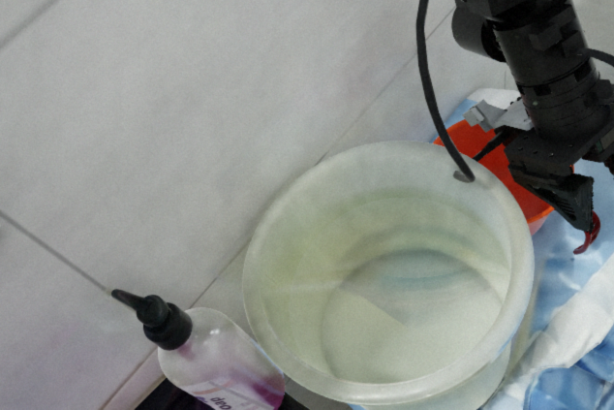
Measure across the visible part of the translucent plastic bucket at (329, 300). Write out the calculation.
Actual size ≈ 23.9 cm
Opposite edges: (256, 229), (522, 317)
Size in the image = √((522 − 256)² + (317 − 229)²) = 280 px
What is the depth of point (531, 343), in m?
0.568
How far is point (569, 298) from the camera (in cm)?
58.0
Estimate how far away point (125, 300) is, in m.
0.378
